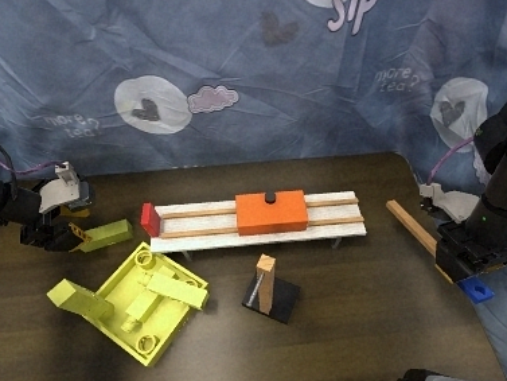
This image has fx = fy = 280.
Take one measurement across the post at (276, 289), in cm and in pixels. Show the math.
Actual size ≈ 9.1 cm
Endpoints: (251, 280), (297, 298)
Apparent size = √((297 − 251)² + (298 − 280)²) = 49 px
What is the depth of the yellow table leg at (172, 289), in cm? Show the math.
Actual size ≈ 12.7 cm
Endpoints: (138, 277), (206, 301)
Apparent size = √((206 − 138)² + (301 − 277)²) = 72 px
Distance from the camera = focal length × actual size ÷ apparent size = 280 × 12.7 ÷ 72 = 49.4 cm
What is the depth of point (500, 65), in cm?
39.6
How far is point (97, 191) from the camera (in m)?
0.644
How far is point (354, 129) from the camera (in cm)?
61.2
